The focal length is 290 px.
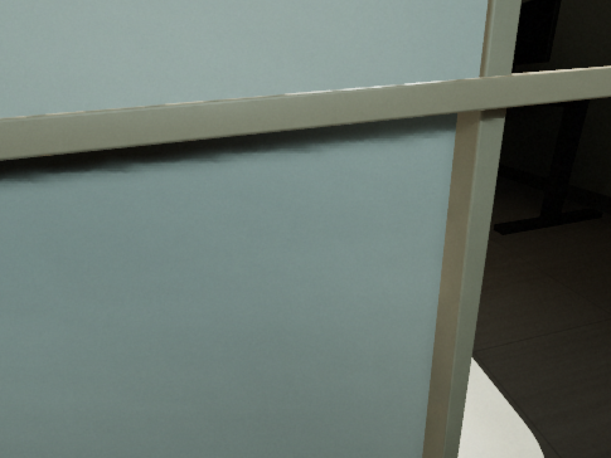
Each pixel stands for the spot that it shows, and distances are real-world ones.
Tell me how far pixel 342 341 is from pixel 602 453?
971 mm

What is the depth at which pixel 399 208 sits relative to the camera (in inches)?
4.28

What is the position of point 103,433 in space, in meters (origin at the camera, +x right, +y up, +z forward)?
(-0.085, -0.086, 0.138)

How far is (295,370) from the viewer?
13.8 cm

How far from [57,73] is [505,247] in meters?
1.75

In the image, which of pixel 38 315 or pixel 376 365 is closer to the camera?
pixel 38 315

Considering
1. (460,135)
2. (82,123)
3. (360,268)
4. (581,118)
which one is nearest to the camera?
(82,123)

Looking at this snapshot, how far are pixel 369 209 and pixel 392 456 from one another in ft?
0.53

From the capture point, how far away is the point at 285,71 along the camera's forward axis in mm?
75

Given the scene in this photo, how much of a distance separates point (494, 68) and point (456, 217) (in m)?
0.05

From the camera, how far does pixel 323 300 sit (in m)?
0.12

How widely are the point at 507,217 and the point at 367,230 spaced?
2026 mm

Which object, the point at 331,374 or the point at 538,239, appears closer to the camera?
the point at 331,374

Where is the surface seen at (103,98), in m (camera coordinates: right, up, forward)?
(-0.050, 0.033, 0.073)

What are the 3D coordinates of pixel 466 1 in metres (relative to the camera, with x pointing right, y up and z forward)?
(0.045, 0.063, 0.073)

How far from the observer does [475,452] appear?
0.753 feet

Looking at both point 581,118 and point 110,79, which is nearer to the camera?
point 110,79

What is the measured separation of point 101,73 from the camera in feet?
0.23

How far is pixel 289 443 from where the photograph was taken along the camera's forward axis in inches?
6.33

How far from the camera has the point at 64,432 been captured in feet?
0.44

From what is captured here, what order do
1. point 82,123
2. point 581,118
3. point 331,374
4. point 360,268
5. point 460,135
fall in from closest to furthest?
point 82,123 → point 460,135 → point 360,268 → point 331,374 → point 581,118

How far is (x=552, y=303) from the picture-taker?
3.527 feet
